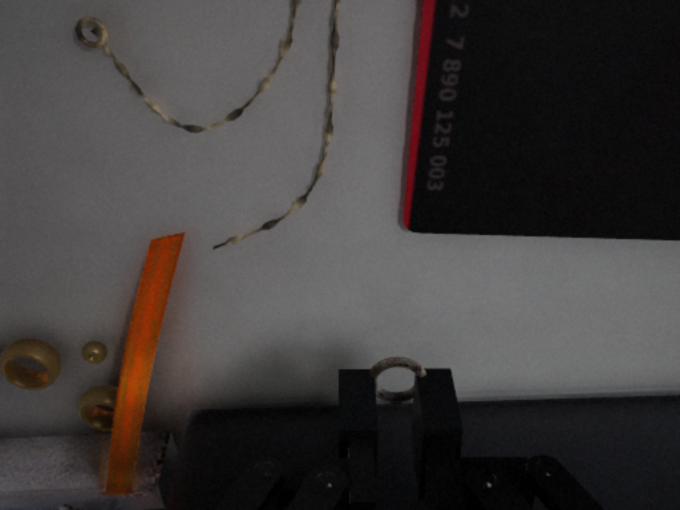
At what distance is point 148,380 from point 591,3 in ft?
0.418

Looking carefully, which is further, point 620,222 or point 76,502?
point 76,502

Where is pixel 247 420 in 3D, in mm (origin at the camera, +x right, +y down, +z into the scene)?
(-24, 43, 191)

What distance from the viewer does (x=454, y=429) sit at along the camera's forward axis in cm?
12.8

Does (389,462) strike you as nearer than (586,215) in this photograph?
No

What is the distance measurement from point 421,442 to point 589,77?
7.4 centimetres

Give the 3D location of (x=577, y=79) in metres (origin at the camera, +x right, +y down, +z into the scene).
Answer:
(0.044, -0.033, 0.136)

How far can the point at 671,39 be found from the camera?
5.19 inches

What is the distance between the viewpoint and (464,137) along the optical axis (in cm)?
14.4

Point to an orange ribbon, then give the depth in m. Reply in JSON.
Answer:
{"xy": [144, 307], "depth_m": 0.169}

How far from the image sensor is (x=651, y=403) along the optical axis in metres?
0.188

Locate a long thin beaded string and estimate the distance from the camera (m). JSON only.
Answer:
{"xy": [284, 43], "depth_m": 0.133}

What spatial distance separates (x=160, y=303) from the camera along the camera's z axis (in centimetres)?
16.8

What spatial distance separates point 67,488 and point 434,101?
13.5cm

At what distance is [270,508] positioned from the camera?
0.169 metres

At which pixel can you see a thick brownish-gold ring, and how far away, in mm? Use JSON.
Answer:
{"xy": [19, 376], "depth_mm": 182}

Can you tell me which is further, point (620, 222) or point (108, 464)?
point (108, 464)

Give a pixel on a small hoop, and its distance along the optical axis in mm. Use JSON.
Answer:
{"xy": [407, 396], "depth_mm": 144}

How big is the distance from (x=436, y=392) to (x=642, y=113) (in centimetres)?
6.7

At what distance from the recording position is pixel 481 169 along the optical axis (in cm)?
14.8

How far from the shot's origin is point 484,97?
13.9 cm
